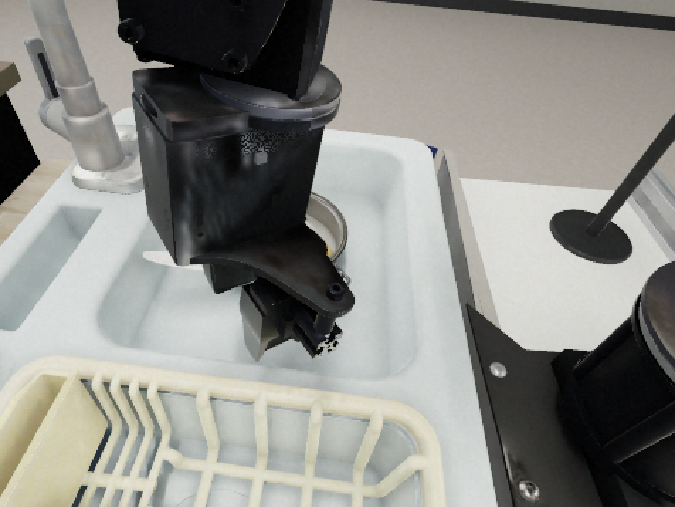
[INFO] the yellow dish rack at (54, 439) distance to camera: 6.3 in
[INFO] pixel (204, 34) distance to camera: 3.5 in
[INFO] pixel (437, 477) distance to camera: 6.4 in
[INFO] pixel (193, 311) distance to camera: 10.8 in
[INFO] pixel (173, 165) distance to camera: 3.8 in
